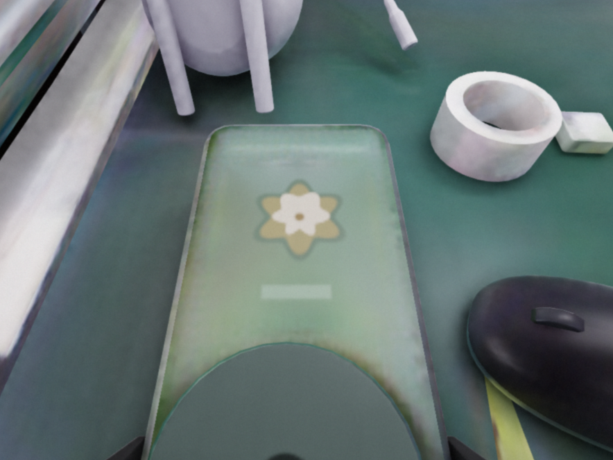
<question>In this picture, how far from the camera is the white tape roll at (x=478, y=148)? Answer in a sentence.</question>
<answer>Judging by eye, the white tape roll at (x=478, y=148) is 183 mm from the camera.</answer>
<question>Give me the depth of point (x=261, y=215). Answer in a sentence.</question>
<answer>Point (x=261, y=215) is at a depth of 130 mm.</answer>
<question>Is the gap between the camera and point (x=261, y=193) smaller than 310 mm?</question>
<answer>yes</answer>
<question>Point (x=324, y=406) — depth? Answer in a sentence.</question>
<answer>The depth of point (x=324, y=406) is 94 mm.</answer>
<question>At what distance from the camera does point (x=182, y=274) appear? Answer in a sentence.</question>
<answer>From where the picture was taken, point (x=182, y=274) is about 116 mm away.</answer>
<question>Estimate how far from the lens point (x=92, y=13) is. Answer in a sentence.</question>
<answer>The camera depth at point (x=92, y=13) is 929 mm.</answer>
